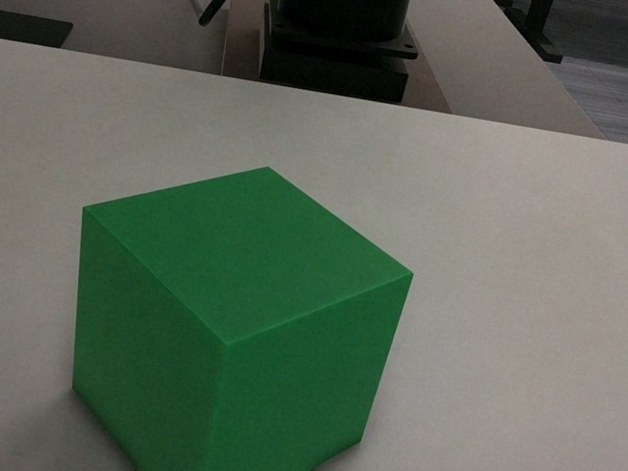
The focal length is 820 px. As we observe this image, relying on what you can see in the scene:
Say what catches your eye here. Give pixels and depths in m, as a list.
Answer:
- green cube [289, 302]: 0.154 m

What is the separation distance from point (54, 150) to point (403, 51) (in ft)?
0.692

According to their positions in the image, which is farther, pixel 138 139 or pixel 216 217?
pixel 138 139

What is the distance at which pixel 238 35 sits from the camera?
494 millimetres

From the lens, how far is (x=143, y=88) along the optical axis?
34.6 cm

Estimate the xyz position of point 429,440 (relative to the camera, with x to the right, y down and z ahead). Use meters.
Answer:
(0.029, 0.051, 0.202)

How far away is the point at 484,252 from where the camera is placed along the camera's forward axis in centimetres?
28.6

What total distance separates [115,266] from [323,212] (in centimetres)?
4.8

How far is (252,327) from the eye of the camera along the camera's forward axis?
0.145 metres

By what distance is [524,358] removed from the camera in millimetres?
238

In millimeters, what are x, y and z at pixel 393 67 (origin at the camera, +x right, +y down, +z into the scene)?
(44, -93, 449)

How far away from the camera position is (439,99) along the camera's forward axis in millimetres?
470

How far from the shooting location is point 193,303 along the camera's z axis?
0.148 metres

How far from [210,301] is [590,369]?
0.138m

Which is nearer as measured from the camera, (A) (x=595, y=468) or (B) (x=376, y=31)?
(A) (x=595, y=468)

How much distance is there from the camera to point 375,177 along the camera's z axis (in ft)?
1.046

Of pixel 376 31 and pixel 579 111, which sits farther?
pixel 579 111

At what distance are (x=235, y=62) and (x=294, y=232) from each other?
29.8 cm
